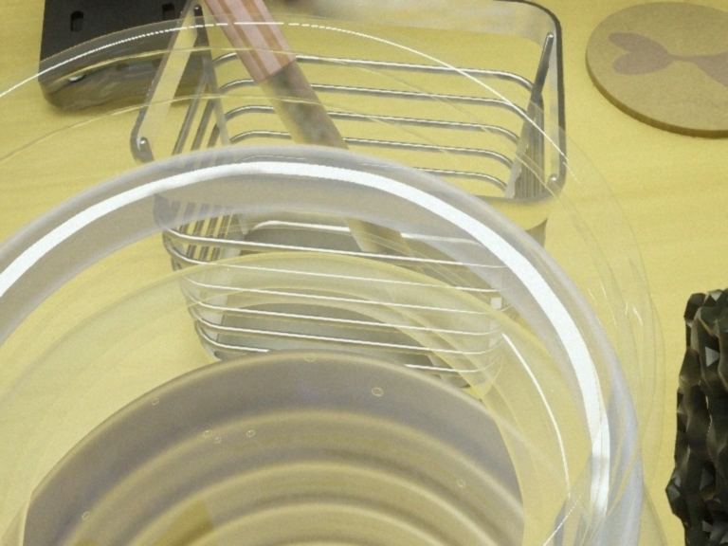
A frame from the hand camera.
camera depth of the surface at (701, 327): 71 mm.
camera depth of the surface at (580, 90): 384 mm.
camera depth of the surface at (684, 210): 339 mm.
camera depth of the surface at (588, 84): 386 mm.
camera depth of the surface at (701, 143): 363 mm.
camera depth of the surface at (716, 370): 69 mm.
